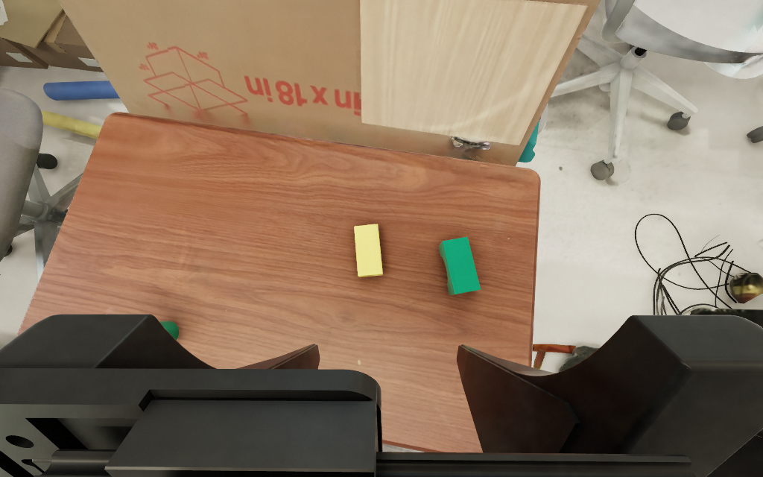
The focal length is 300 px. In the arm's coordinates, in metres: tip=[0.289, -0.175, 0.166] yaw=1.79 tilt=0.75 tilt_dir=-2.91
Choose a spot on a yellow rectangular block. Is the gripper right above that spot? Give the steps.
Yellow rectangular block: at (372, 255)
Going straight down, the gripper lands at: (388, 326)
Offset right in the image ≈ -0.018 m
Offset up in the image ≈ 0.080 m
Image right, in the arm's axes = (cos(yaw), sin(yaw)) = (cos(1.79), sin(1.79)) = (-0.217, 0.976)
Image up, in the arm's axes = (-sin(yaw), cos(yaw)) = (-0.976, -0.217)
Move = offset right * image right + offset up * image up = -0.018 * (-0.217, 0.976) + 0.080 * (-0.976, -0.217) = (-0.074, -0.035) m
Goal = tip + move = (0.289, -0.175) + (-0.074, -0.035) = (0.215, -0.210) m
Distance to move = sqrt((-0.074)^2 + (-0.035)^2) = 0.082 m
Lined up (within 0.02 m)? 0.082 >= 0.02, so no
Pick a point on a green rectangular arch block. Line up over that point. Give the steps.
Green rectangular arch block: at (463, 283)
Going straight down, the gripper lands at: (388, 326)
Offset right in the image ≈ 0.081 m
Offset up in the image ≈ 0.046 m
Image right, in the arm's axes = (cos(yaw), sin(yaw)) = (cos(1.79), sin(1.79)) = (-0.217, 0.976)
Image up, in the arm's axes = (-sin(yaw), cos(yaw)) = (-0.976, -0.217)
Move = offset right * image right + offset up * image up = 0.081 * (-0.217, 0.976) + 0.046 * (-0.976, -0.217) = (-0.062, 0.069) m
Goal = tip + move = (0.289, -0.175) + (-0.062, 0.069) = (0.227, -0.106) m
Distance to move = sqrt((-0.062)^2 + 0.069^2) = 0.093 m
Lined up to begin with (within 0.02 m)? 0.093 >= 0.02, so no
